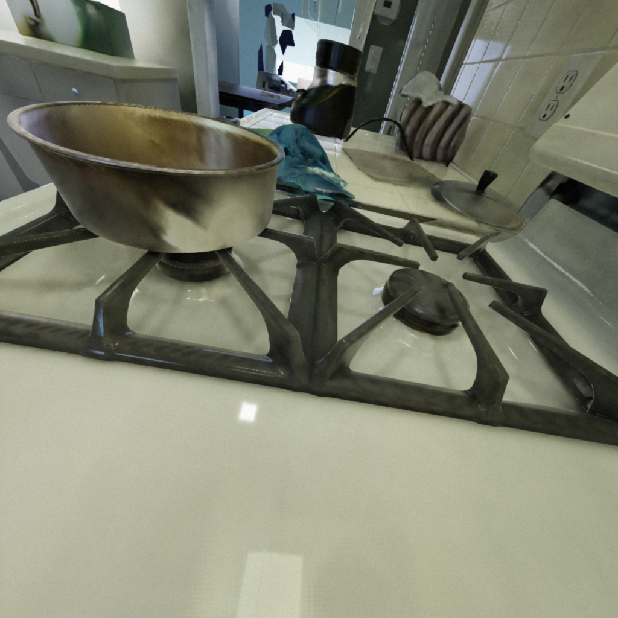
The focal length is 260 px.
Q1. Distance, the burner grate located at (496, 412) to the blender located at (312, 108)? A rough figure will do.
A1. Best guess: 80 cm.

Q2. what is distance of the burner grate located at (496, 412) to the camera
A rough figure will do.
A2. Close to 15 cm.

Q3. Estimate the distance that separates the saucepan located at (153, 200) and the silver pot lid located at (480, 200). A rough figure will do.
A3. Around 48 cm, point to point.

Q4. The blender located at (312, 108) vs the spot at pixel (270, 158), which is nearer the lens?
A4. I'd say the spot at pixel (270, 158).

Q5. How far back from the lens is the saucepan located at (153, 200)? A rough figure will do.
A5. Looks like 14 cm.

Q6. what is distance of the silver pot lid located at (480, 200) to the camera
A rough figure will do.
A6. Depth: 43 cm.

Q7. Range to the spot at pixel (146, 324)? A rough figure will do.
A7. Maybe 20 cm.

